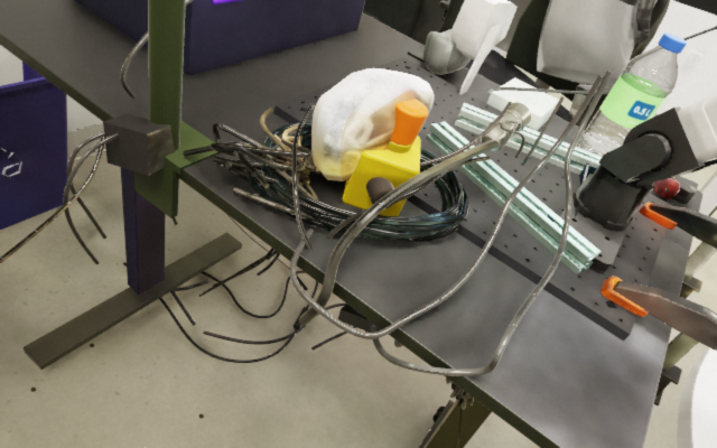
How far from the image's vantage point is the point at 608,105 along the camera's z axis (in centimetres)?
71.0

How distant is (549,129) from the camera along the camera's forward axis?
82.5cm

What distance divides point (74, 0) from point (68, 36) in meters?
0.113

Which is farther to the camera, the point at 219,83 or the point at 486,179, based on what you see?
the point at 219,83

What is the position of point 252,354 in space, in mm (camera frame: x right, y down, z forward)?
(-280, 345, 1375)

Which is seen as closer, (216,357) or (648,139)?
(648,139)

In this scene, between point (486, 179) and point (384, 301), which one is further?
point (486, 179)

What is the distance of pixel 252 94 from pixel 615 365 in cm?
50.6

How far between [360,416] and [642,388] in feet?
3.147

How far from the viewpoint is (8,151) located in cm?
133.2

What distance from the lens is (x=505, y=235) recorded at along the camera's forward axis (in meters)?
0.557

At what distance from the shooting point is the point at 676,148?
1.672 feet

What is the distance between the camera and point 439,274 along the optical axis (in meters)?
0.499

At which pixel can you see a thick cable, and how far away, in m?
(331, 273), 0.444 m

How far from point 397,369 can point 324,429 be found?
0.938ft

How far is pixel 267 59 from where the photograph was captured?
29.30 inches

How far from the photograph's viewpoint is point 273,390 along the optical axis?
4.306ft

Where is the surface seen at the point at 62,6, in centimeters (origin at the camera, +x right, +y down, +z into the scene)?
(-40.0, -29.4, 70.2)
